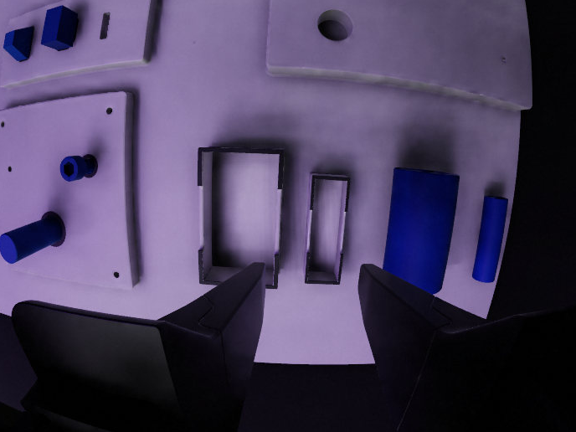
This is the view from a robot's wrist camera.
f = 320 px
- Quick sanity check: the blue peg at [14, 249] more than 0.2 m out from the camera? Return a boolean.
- false
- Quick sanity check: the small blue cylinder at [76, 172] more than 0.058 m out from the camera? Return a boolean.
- true
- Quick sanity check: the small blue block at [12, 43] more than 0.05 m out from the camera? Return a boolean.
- true
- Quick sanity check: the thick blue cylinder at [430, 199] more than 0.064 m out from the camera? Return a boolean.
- true
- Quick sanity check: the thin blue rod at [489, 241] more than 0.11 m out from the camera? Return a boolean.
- true
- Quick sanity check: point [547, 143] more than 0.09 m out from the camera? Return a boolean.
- true
